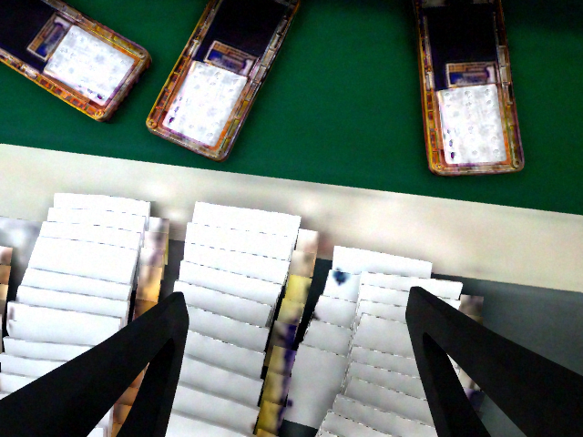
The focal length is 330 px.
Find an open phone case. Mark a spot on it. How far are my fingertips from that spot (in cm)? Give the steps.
Where the fingertips would meet: at (296, 302), depth ≈ 11.3 cm
Open phone case: at (468, 62), depth ≈ 20.3 cm
Forward = object depth − fingertip depth = 20.3 − 11.3 = 9.0 cm
Right of the fingertips ≈ 10.7 cm
Down from the fingertips ≈ -12.4 cm
Straight-line distance = √(forward² + right² + down²) = √(9.0² + 10.7² + (-12.4)²) = 18.7 cm
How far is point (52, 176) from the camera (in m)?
0.201
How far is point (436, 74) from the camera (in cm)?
20.4
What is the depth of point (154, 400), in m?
0.092
